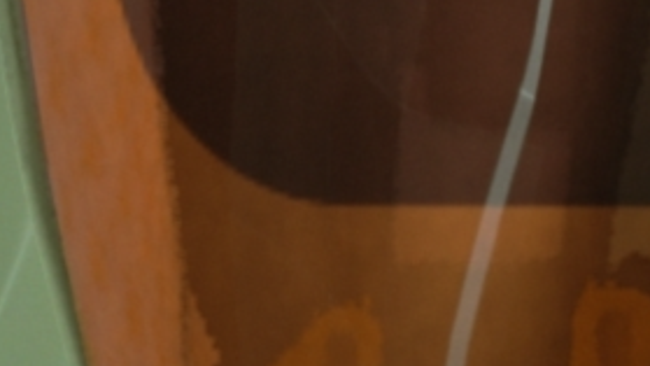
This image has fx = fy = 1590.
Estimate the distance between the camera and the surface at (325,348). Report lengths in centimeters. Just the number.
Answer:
6.9
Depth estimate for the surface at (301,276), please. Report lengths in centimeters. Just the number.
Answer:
6.8
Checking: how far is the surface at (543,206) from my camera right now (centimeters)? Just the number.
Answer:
6.6
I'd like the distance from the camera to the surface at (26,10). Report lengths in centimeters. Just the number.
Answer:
7.7
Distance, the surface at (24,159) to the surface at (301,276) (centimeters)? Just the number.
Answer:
2.1
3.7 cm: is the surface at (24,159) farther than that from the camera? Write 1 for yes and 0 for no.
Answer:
1
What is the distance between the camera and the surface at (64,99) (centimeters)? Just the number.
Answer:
7.5
